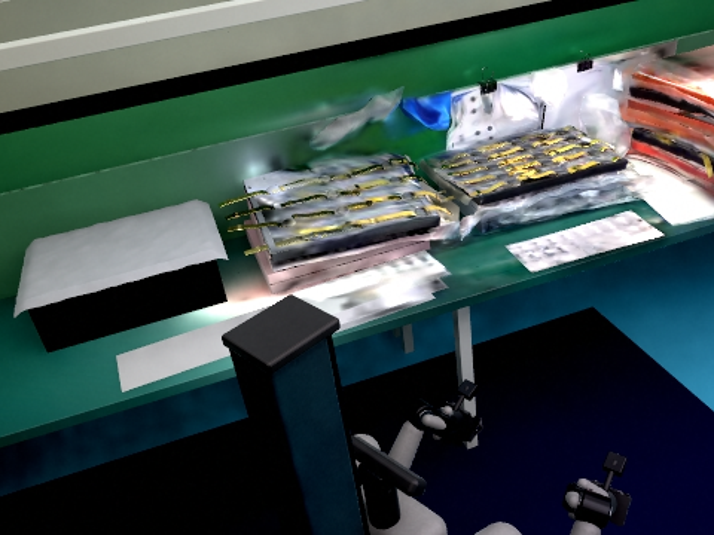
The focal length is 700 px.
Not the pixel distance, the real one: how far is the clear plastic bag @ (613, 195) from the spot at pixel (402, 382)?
about 1.06 meters
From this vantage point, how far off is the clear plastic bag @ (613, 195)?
about 2.11 meters
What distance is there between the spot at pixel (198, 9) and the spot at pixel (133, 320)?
about 0.86 meters
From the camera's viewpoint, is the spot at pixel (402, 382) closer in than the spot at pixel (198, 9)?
no
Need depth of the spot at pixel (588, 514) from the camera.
about 1.35 meters
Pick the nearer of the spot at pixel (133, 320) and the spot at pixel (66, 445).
the spot at pixel (133, 320)
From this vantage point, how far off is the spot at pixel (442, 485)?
about 2.22 meters
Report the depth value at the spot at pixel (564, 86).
about 2.30 meters
